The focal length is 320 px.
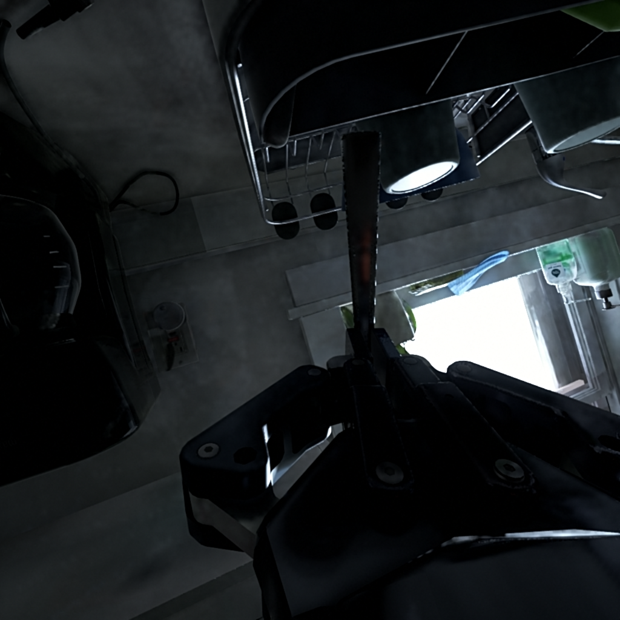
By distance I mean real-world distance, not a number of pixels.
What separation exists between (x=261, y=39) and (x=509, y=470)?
18.8 cm

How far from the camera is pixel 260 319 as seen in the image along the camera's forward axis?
63.5 centimetres

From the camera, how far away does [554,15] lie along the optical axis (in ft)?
0.627

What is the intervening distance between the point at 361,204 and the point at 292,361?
1.690ft

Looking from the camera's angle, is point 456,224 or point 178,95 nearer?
point 178,95

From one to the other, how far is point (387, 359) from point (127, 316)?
0.412 m

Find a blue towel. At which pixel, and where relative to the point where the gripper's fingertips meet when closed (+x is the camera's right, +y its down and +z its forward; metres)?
(460, 286), offset (0.323, -0.073, 0.584)

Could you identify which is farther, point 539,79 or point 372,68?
point 539,79

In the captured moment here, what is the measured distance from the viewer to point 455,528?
0.207 feet

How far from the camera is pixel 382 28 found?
13.5cm

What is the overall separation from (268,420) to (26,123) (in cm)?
40.5

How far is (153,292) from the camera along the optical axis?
1.944 feet

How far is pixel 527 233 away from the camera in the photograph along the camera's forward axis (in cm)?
77.5

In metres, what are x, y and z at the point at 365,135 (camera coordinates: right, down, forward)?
(0.026, -0.082, 0.152)

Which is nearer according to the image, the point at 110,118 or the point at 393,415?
the point at 393,415

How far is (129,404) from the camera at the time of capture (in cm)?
32.3

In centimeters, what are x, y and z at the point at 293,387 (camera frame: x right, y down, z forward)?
(-0.6, 2.6, 10.9)

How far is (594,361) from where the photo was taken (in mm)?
916
